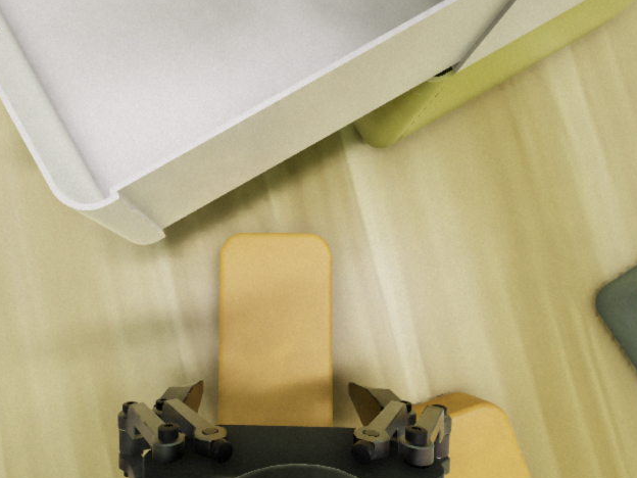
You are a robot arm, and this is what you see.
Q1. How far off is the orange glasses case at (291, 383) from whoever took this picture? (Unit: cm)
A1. Around 19.9 centimeters.

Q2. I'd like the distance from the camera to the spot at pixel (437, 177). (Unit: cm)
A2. It's about 27.8 centimeters away.

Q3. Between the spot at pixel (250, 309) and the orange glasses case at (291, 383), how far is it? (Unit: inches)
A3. I'd say 1.9 inches.

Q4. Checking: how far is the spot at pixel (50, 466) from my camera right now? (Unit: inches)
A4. The spot at pixel (50, 466) sits about 7.5 inches away.

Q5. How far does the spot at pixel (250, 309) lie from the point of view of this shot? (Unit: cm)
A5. 20.4 centimeters or so.

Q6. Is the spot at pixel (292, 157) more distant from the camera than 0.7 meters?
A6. No.

